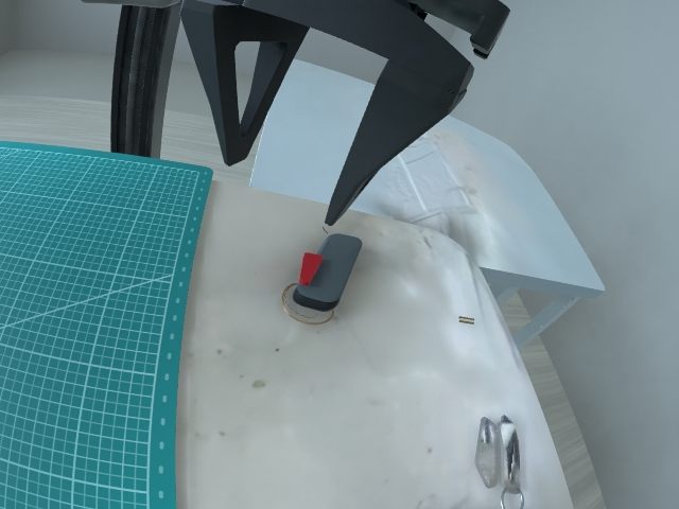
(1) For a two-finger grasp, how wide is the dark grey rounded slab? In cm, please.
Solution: Around 2.9cm across.
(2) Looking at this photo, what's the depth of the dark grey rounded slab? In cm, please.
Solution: Its depth is about 17.8cm.
